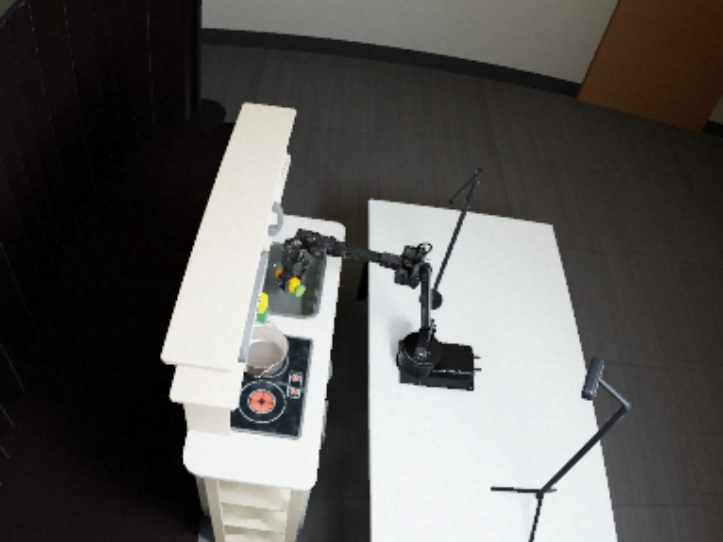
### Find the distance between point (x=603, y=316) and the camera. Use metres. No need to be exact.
2.6

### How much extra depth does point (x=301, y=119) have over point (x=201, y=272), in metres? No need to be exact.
1.9

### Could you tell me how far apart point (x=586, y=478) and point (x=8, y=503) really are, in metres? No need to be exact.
1.7

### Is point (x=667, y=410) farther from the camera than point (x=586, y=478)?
yes

